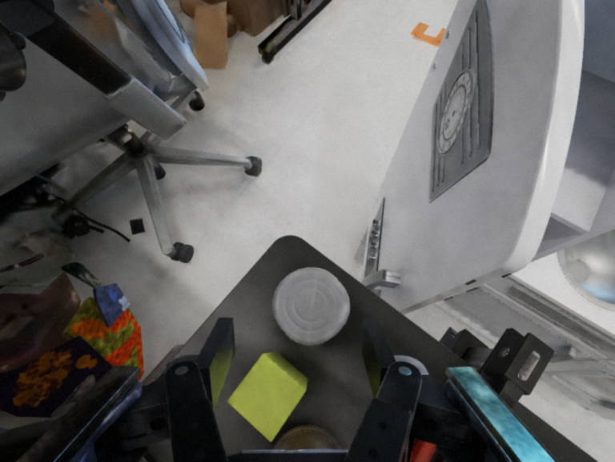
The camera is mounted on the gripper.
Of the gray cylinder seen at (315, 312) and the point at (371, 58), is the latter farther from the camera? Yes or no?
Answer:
yes
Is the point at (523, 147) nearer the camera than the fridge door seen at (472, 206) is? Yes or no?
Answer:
yes
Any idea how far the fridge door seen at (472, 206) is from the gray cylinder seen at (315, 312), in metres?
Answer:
approximately 0.11 m
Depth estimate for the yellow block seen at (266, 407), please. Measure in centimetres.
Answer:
approximately 16 cm
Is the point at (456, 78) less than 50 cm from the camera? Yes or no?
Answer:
yes
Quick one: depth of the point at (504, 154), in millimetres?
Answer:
approximately 142 mm
